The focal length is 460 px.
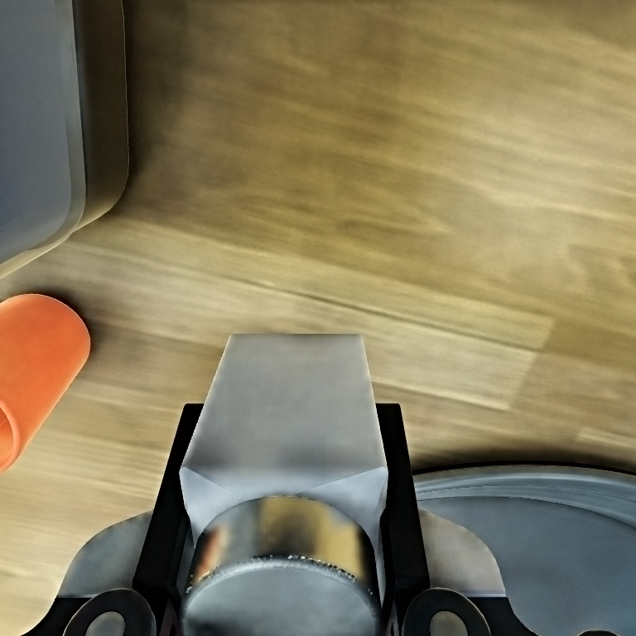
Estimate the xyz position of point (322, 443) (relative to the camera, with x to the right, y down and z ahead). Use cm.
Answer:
(0.1, 2.2, 8.1)

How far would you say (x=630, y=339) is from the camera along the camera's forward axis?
16.6 centimetres

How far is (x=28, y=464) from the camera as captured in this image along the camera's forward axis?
0.620 feet

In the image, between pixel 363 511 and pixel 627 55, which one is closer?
pixel 363 511

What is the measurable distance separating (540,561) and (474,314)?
135 mm

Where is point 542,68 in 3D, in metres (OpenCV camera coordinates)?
(0.063, -0.069, 0.128)

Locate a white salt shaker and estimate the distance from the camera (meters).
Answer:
[298,479], 0.074 meters

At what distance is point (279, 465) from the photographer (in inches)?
2.98

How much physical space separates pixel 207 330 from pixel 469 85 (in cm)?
11.3

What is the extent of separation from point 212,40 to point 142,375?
113 mm

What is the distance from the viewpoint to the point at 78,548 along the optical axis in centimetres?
21.1

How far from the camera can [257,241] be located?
0.489 ft

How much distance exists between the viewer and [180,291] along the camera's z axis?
0.16 meters

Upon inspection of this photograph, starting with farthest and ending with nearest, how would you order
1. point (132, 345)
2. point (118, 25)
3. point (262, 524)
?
point (132, 345) > point (118, 25) > point (262, 524)

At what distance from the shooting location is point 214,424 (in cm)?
8.5

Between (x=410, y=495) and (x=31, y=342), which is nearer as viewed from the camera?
(x=410, y=495)

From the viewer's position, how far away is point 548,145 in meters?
0.14

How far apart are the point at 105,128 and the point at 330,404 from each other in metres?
0.09
